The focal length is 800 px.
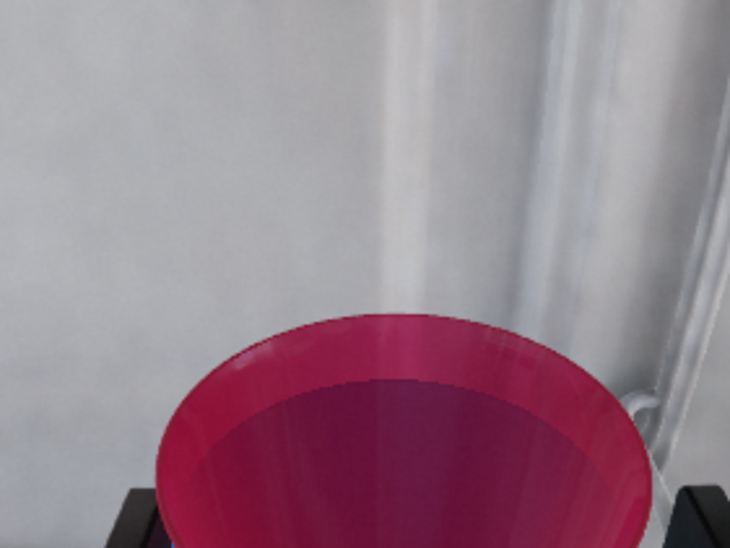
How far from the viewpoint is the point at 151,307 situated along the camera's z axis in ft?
0.575

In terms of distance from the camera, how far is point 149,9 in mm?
142

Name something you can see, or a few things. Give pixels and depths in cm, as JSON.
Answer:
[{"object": "pink cup", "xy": [481, 536], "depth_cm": 16.7}]

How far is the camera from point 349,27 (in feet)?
0.490

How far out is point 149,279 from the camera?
0.171 metres

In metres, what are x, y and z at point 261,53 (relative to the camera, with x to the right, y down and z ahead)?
(-0.020, -0.043, 0.150)

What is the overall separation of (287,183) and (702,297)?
0.088 metres

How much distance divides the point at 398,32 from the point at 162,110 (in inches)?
1.89

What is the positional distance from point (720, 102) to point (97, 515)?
0.620 feet

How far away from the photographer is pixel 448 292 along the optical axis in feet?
0.621

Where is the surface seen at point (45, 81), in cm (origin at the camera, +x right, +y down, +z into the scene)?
(-6.2, -3.9, 14.6)

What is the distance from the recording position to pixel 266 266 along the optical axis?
174 millimetres

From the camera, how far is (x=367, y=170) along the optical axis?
0.541 ft

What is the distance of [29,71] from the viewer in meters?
0.145
